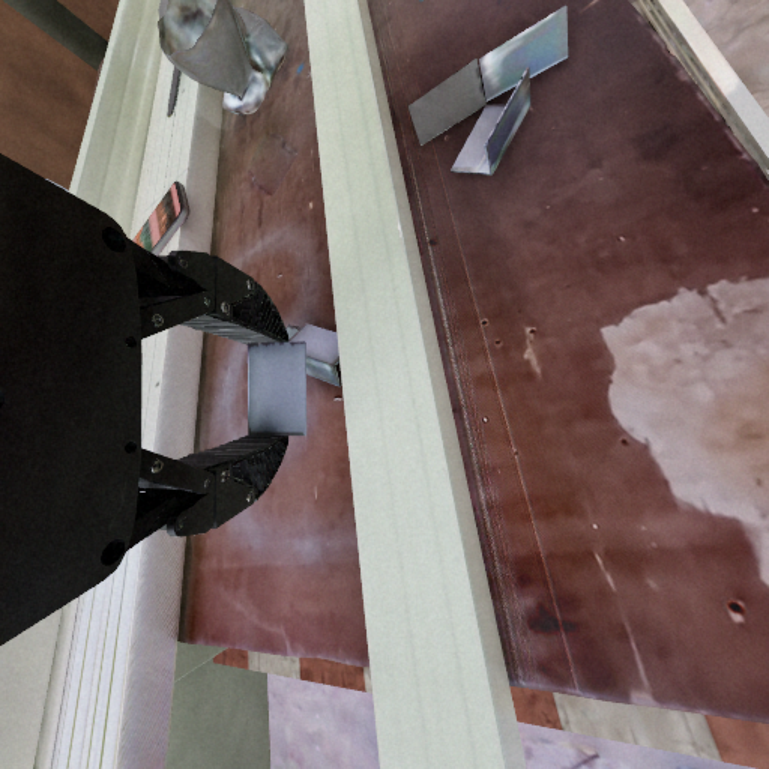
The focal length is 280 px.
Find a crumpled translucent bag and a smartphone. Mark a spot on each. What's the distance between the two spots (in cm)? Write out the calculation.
Crumpled translucent bag: at (218, 45), depth ≈ 33.1 cm
Smartphone: at (158, 220), depth ≈ 38.7 cm
Difference across the image ≈ 20.6 cm
Depth difference = 38.7 - 33.1 = 5.6 cm
Distance = √(difference across the image² + depth difference²) = √(20.6² + 5.6²) = 21.3 cm
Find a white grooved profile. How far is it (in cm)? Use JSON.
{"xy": [86, 652], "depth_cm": 28.6}
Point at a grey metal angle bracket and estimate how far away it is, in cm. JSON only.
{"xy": [440, 110], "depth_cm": 23.9}
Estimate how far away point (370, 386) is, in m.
0.188
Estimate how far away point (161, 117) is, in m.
0.494
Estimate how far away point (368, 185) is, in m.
0.224
